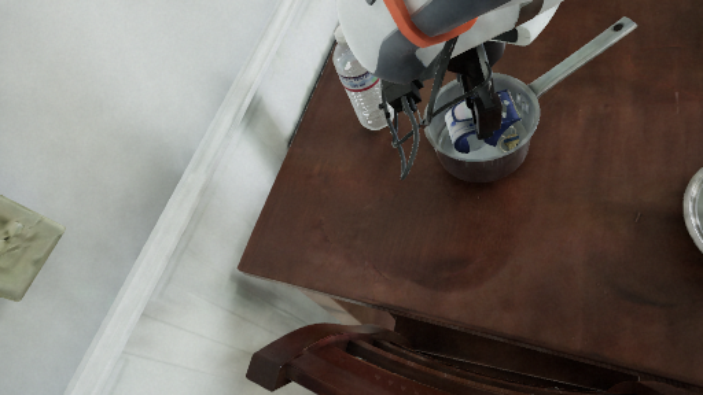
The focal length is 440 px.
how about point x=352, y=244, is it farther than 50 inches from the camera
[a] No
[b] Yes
[a] No

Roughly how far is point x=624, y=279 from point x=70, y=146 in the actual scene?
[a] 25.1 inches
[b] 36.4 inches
[a] 25.1 inches

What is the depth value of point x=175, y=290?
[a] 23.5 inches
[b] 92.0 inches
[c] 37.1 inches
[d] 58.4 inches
[a] 23.5 inches

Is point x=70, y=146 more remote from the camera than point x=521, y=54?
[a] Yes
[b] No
[b] No

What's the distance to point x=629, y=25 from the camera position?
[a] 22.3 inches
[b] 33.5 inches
[a] 22.3 inches

